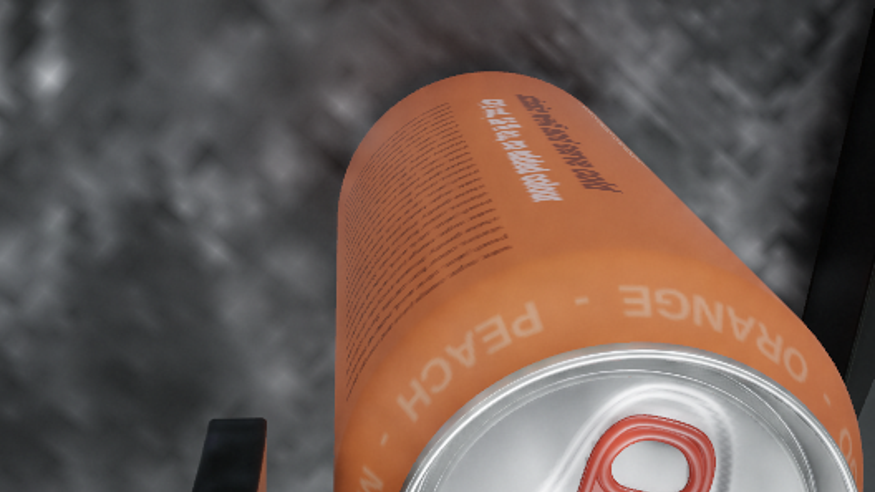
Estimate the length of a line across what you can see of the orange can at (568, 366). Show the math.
True size ~ 6.2 cm
Opposite edges: (334, 366), (834, 366)
Size in pixels = 834 - 334 = 500 px
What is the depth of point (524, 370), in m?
0.133
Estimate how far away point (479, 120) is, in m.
0.220
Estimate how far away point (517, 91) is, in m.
0.243
